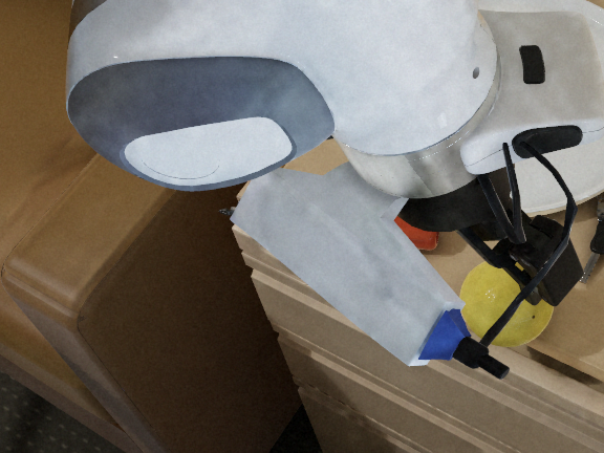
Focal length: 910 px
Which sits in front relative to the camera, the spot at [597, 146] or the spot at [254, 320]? spot at [597, 146]
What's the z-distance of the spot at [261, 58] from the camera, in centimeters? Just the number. 34.2
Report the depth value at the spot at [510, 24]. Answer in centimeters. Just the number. 42.7
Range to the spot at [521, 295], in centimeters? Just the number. 44.1
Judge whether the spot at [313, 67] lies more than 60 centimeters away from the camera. No
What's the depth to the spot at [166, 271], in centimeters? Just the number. 90.3
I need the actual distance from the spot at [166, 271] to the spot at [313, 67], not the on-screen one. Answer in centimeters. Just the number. 58.1
